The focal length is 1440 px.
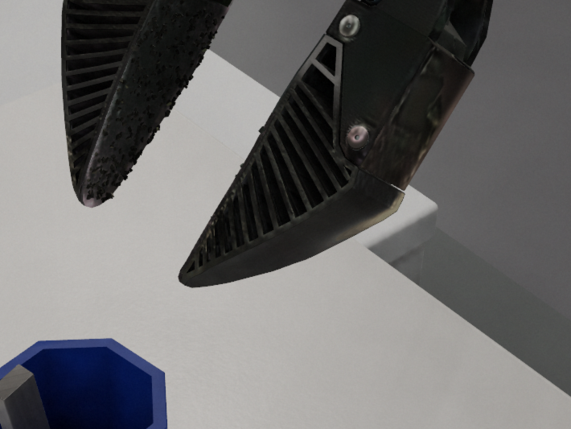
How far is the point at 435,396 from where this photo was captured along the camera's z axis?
55.3 centimetres

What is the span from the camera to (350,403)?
548 millimetres

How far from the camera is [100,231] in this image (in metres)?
0.62

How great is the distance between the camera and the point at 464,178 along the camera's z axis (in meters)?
1.94

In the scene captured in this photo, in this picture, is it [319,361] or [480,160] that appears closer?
[319,361]

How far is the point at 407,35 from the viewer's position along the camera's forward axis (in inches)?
12.08

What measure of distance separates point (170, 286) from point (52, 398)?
20.4cm

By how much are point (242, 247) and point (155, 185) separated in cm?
33.1

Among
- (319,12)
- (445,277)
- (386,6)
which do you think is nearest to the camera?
(386,6)

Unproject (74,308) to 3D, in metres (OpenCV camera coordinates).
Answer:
(-0.086, 0.038, 0.583)

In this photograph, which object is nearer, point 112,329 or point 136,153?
point 136,153

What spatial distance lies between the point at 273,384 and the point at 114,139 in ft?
0.73

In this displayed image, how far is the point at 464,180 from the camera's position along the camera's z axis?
193.6cm

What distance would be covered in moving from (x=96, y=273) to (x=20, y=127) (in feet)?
0.37

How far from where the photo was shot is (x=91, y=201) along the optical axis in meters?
0.35

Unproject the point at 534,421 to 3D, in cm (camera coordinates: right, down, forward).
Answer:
(9.4, 7.8, 54.5)

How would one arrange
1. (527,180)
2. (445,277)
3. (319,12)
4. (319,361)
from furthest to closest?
(319,12) > (527,180) > (445,277) > (319,361)

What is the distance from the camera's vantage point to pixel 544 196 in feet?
6.29

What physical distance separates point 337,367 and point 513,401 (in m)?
0.07

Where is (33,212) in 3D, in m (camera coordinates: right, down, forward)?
(-0.110, -0.001, 0.629)

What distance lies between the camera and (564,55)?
218.6 centimetres

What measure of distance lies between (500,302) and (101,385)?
1.40m

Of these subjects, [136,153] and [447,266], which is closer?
[136,153]
